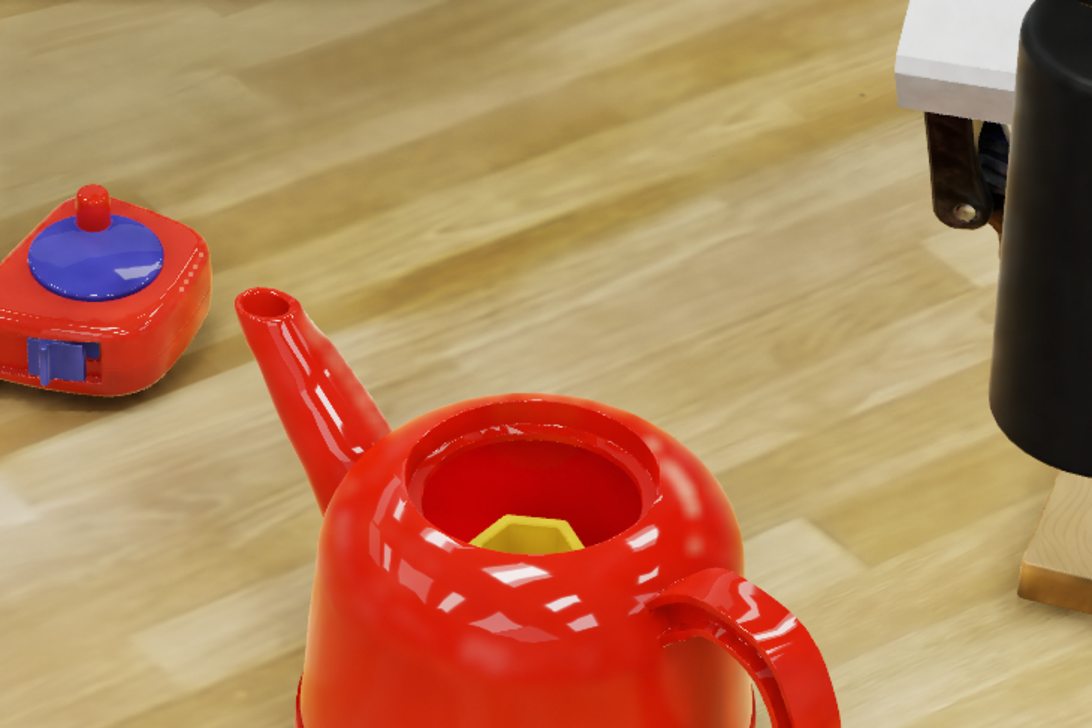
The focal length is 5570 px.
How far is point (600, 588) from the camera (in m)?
1.258
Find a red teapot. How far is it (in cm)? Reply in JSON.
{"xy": [579, 668], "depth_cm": 125.7}
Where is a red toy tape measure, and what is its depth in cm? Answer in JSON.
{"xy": [106, 295], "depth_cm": 143.2}
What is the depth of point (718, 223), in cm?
152.5
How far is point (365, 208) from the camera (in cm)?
152.2
